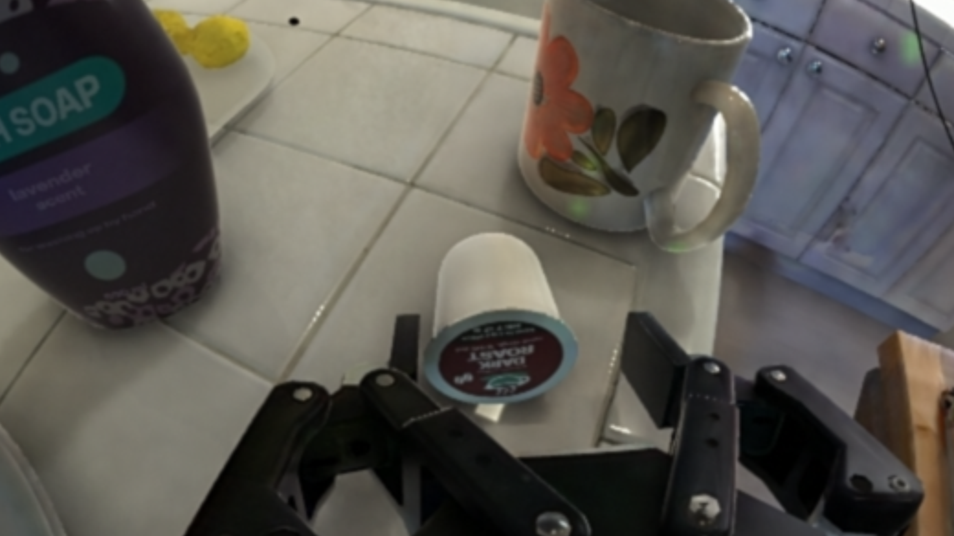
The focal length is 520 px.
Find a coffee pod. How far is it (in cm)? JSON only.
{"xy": [481, 340], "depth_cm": 15.3}
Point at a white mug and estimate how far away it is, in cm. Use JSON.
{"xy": [615, 140], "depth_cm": 18.4}
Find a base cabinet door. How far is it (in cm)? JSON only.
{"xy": [844, 138], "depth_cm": 91.8}
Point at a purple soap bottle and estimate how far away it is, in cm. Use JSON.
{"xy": [110, 189], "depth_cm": 14.1}
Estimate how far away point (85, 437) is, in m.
0.17
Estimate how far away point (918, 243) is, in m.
0.96
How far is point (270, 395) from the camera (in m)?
0.11
